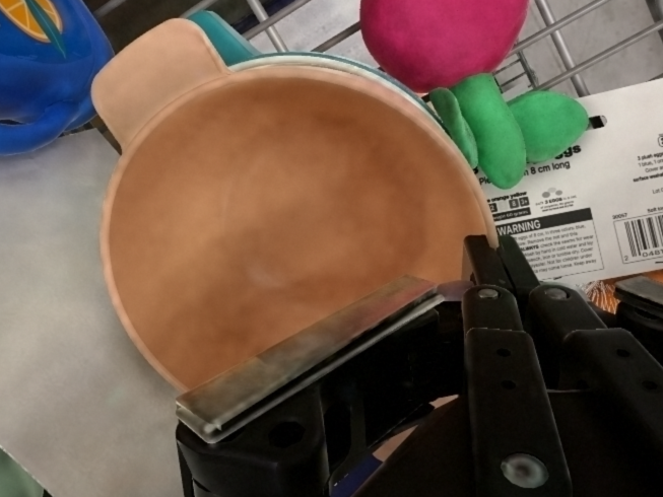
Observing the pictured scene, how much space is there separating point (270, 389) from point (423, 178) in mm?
126

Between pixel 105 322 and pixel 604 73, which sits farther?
pixel 604 73

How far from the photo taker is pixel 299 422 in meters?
0.090

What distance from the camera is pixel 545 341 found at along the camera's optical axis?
0.404 ft

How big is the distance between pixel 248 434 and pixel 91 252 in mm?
154

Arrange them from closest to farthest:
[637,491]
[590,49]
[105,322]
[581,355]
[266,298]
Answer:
1. [637,491]
2. [581,355]
3. [105,322]
4. [266,298]
5. [590,49]

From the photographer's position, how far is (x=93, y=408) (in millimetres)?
181

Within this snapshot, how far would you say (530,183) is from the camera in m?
0.226

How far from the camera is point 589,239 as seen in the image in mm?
218

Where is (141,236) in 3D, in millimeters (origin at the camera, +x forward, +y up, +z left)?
(194, 4, 62)

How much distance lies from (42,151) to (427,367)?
0.185m

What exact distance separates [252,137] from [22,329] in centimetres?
9.3

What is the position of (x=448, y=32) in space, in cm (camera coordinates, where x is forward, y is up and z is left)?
(18.2, 7.3, -3.9)

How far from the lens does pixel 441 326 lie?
0.409 feet

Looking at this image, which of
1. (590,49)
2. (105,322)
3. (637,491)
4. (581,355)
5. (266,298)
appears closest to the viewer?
(637,491)

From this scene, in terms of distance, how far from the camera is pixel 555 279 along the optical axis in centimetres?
22.1

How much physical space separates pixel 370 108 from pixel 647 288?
105 millimetres

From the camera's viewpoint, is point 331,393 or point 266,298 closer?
point 331,393

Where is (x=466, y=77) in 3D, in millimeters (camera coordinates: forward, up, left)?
(198, 62, -49)

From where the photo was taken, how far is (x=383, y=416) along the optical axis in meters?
0.125

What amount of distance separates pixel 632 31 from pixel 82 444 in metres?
0.959

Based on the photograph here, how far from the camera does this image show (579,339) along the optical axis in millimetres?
99

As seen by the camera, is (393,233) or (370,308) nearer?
(370,308)
